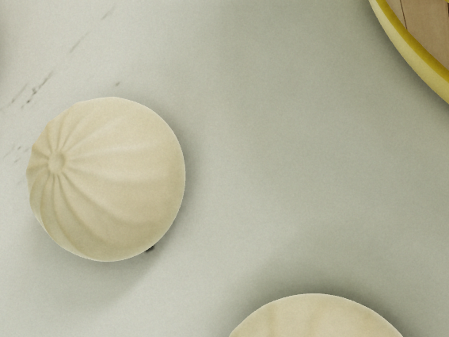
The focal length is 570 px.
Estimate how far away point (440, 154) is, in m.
0.151
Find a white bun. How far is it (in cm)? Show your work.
Position in the image: (79, 212)
Edges: (85, 258), (125, 99)
Apparent size = sqrt((125 - 85)^2 + (258 - 99)^2) = 164 px
Actual size: about 4.9 cm
Distance from the camera = focal length * actual size / apparent size = 570 * 4.9 / 164 = 17.0 cm
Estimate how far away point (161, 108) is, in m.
0.195
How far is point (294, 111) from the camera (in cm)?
17.2
